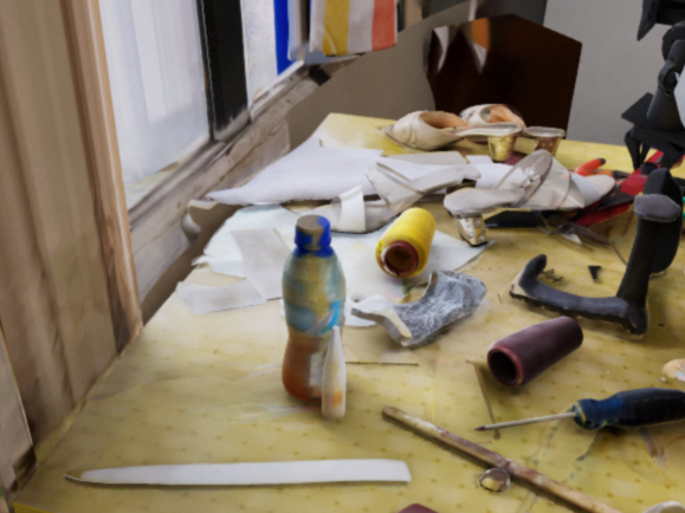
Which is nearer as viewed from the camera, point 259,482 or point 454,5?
point 259,482

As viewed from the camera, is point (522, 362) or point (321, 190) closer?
point (522, 362)

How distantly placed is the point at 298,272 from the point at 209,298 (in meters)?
0.262

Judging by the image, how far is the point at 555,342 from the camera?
2.551ft

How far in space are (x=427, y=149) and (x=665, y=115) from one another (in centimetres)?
47.1

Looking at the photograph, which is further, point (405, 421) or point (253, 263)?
point (253, 263)

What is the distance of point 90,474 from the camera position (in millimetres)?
642

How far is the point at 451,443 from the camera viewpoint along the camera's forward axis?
686mm

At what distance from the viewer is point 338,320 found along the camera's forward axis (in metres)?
0.699

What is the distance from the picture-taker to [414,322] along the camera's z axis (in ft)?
2.781

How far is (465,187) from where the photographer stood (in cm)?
108.5

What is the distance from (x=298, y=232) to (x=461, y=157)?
693 mm

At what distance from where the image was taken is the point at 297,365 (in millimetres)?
721

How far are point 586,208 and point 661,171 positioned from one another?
124mm

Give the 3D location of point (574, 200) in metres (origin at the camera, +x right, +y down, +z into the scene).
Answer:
(0.333, -0.081, 1.055)

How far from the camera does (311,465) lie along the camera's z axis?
65.9 centimetres

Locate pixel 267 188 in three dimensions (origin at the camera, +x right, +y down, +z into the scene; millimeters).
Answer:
(-115, -105, 1127)
